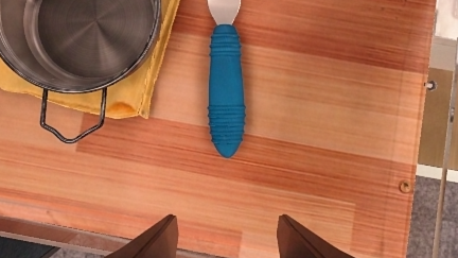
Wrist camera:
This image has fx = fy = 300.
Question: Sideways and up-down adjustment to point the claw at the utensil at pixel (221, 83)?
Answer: left 0.4 cm; up 0.4 cm

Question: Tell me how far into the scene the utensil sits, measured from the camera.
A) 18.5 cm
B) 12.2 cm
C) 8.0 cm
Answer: A) 18.5 cm

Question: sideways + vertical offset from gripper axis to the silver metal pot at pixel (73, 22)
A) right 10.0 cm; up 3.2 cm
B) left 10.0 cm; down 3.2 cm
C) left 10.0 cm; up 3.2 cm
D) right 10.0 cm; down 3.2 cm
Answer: C) left 10.0 cm; up 3.2 cm

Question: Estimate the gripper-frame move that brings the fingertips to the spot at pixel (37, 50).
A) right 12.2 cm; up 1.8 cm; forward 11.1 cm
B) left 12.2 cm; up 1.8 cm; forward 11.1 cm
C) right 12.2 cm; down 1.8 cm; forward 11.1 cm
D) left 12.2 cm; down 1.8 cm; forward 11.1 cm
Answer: B) left 12.2 cm; up 1.8 cm; forward 11.1 cm

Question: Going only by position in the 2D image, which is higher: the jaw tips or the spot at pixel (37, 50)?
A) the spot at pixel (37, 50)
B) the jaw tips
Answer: A) the spot at pixel (37, 50)

